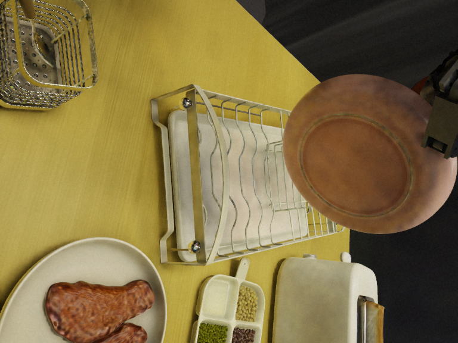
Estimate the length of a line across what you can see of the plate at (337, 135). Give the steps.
True span: about 19.9 cm
Edge pixels: (330, 78), (404, 230)
Span in the image = sqrt((404 - 330)^2 + (230 - 78)^2) = 169 px
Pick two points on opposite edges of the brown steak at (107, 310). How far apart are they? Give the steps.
True span: about 13.0 cm
Edge pixels: (46, 312), (147, 310)
Span in the image = sqrt((147 - 46)^2 + (312 - 310)^2) = 101 px
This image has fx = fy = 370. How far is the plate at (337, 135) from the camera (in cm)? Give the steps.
Depth = focal length * true span / span in the image = 370 * 19.9 / 169 = 43.6 cm
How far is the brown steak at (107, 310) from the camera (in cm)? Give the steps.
Depth = focal length * true span / span in the image = 370 * 13.0 / 101 = 47.6 cm
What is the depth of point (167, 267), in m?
0.566
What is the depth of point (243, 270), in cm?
66.2
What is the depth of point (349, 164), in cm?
44.4
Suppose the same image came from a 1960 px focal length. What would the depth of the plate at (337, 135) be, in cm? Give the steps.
Depth = focal length * true span / span in the image = 1960 * 19.9 / 169 = 230.8 cm
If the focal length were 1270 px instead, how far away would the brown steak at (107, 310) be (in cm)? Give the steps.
Depth = focal length * true span / span in the image = 1270 * 13.0 / 101 = 163.5 cm
